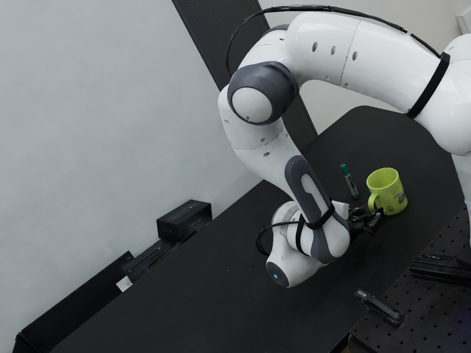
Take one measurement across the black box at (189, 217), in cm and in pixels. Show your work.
Real size ≈ 23.0 cm
Edge pixels: (158, 236), (211, 205)
Size in the image = √((211 - 158)² + (236 - 205)²) = 61 px
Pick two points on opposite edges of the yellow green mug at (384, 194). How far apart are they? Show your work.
Real size ≈ 12.5 cm
Edge pixels: (376, 170), (392, 215)
Size in the image = √((392 - 376)² + (215 - 170)²) = 48 px
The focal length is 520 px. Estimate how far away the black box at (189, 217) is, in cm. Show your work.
Depth = focal length × real size / size in the image = 520 × 23.0 / 61 = 196.1 cm
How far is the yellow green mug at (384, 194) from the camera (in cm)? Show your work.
Depth = focal length × real size / size in the image = 520 × 12.5 / 48 = 135.4 cm
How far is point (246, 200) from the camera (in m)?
1.697
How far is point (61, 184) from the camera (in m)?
1.797
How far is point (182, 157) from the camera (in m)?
2.024
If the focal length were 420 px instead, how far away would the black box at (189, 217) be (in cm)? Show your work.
Depth = focal length × real size / size in the image = 420 × 23.0 / 61 = 158.4 cm
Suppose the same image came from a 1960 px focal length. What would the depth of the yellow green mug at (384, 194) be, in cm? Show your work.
Depth = focal length × real size / size in the image = 1960 × 12.5 / 48 = 510.4 cm
